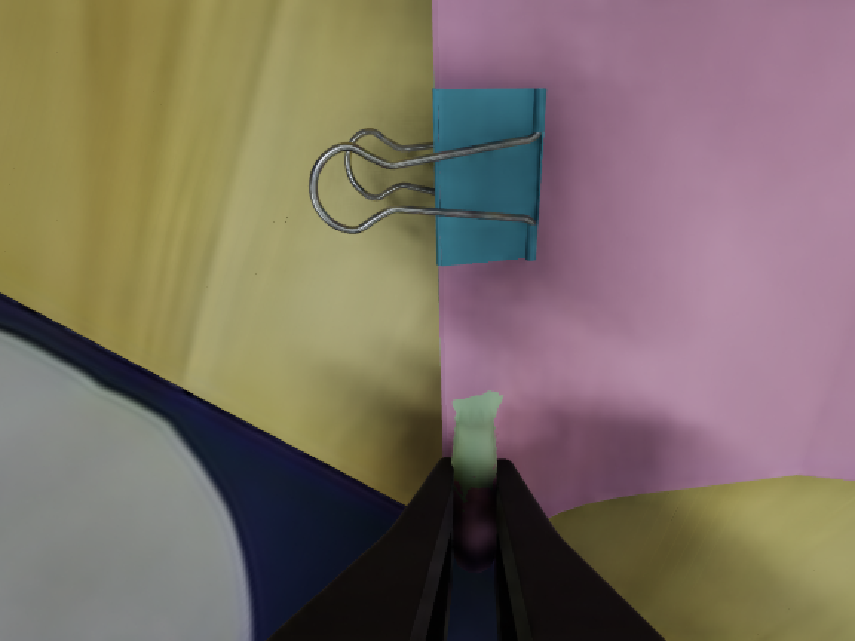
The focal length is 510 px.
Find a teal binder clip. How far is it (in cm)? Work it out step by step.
Pixel: (475, 146)
Edges: (310, 176), (541, 176)
Span in pixels = 541 - 310 = 231 px
Physical span ≈ 4.3 cm
Distance = focal length * physical span / span in pixels = 510 * 4.3 / 231 = 9.5 cm
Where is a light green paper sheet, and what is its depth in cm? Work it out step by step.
Pixel: (478, 420)
Edges: (475, 488), (478, 395)
Span in pixels = sqrt((478 - 475)^2 + (488 - 395)^2) = 93 px
Physical span ≈ 1.9 cm
Distance = focal length * physical span / span in pixels = 510 * 1.9 / 93 = 10.4 cm
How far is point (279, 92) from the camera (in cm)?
13.6
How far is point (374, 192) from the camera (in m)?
0.143
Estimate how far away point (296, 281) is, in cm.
16.1
